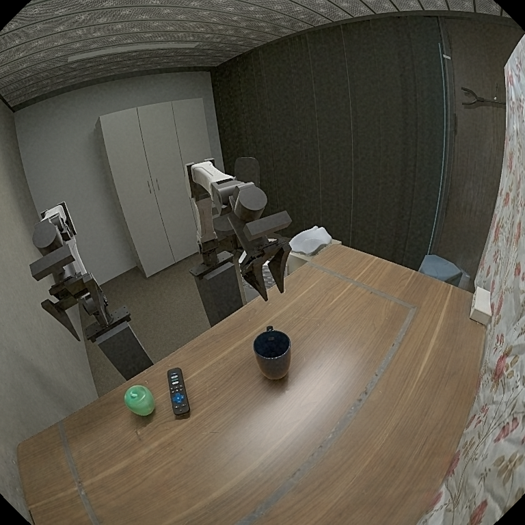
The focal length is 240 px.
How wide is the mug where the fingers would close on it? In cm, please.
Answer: Close to 8.0 cm.
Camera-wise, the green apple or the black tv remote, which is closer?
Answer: Looks like the green apple.
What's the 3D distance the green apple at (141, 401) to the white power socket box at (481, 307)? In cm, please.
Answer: The distance is about 99.0 cm.
